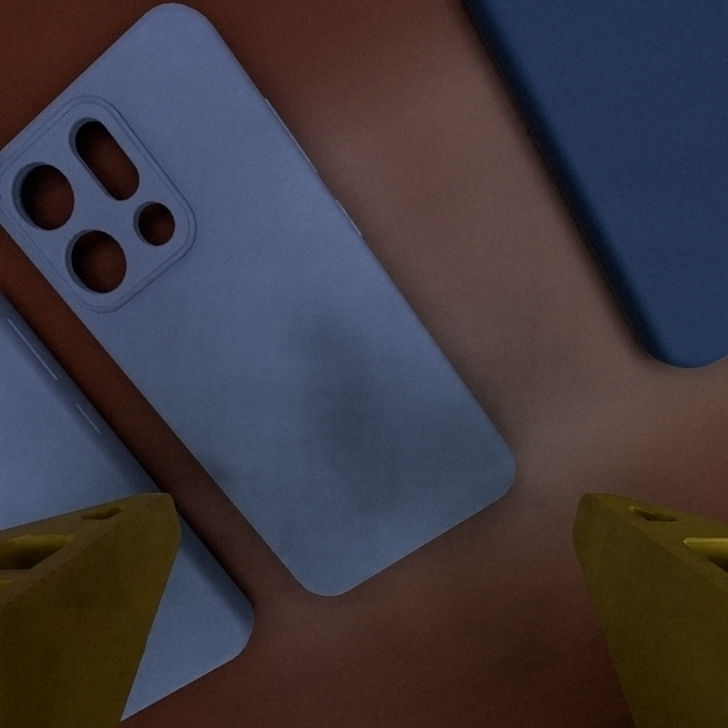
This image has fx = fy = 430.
Can you measure the surface at (x=35, y=229) to the light blue phone case at (x=259, y=321)? No need to be exact. Answer: 6cm
Estimate how far from the lens the surface at (x=701, y=21) is. No need to be exact. Answer: 9cm
The surface at (x=105, y=338) is how far from the camera? No need to be exact. Answer: 11cm
